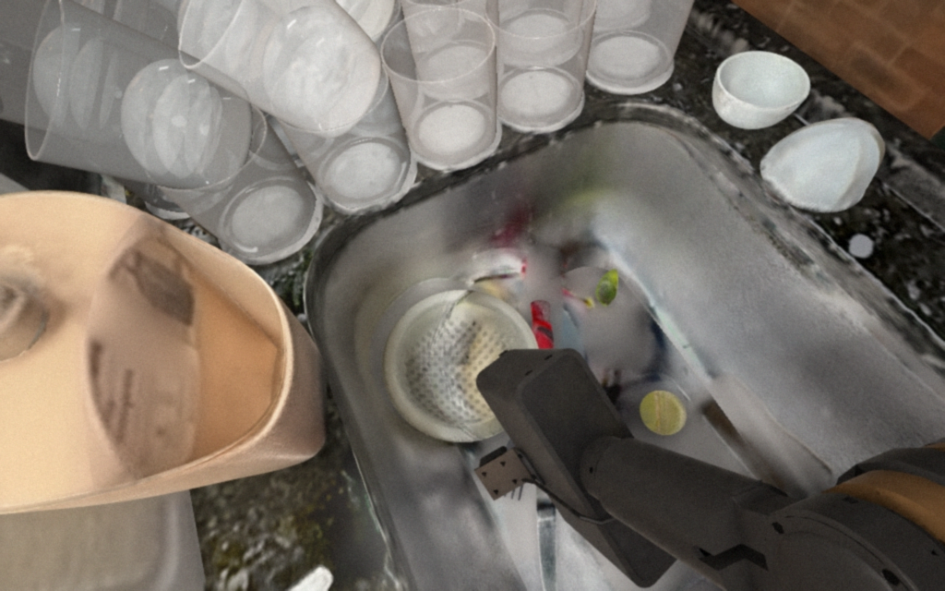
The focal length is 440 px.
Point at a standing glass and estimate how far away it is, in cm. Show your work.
Location: (282, 199)
Opposite edges: (210, 232), (294, 161)
Size in pixels = sqrt((294 - 210)**2 + (232 - 161)**2) = 110 px
Physical size ~ 7.5 cm
Depth = focal length * physical size / size in pixels = 440 * 7.5 / 110 = 30.0 cm
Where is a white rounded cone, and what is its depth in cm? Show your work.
Location: (832, 178)
Opposite edges: (801, 127), (853, 205)
Size in pixels = sqrt((853 - 801)**2 + (205 - 127)**2) = 94 px
Physical size ~ 6.4 cm
Depth = focal length * physical size / size in pixels = 440 * 6.4 / 94 = 30.0 cm
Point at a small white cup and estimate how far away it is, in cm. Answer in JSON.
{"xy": [746, 77], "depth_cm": 35.5}
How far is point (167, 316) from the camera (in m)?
0.199
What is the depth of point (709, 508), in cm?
16.1
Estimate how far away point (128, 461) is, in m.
0.156
